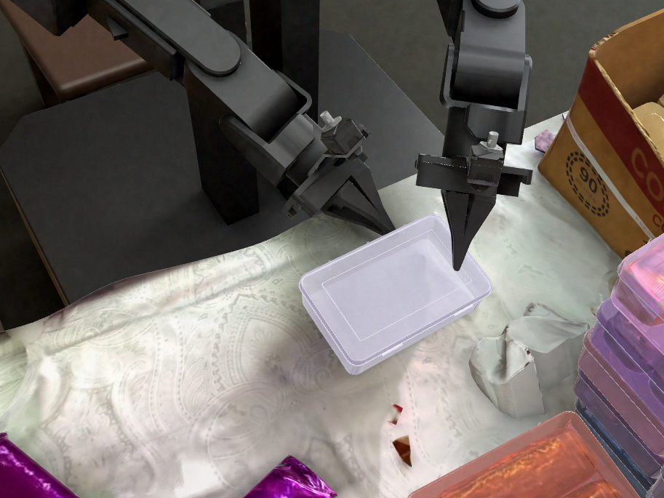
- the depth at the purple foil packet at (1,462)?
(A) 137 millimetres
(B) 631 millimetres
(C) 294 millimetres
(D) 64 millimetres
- (B)
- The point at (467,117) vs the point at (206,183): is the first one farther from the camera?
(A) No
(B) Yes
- (A)
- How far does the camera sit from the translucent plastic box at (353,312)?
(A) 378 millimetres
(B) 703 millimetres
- (B)
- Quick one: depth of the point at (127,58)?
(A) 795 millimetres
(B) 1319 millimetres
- (B)
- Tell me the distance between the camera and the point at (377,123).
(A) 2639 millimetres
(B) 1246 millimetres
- (B)
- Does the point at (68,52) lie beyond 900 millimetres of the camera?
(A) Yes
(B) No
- (A)
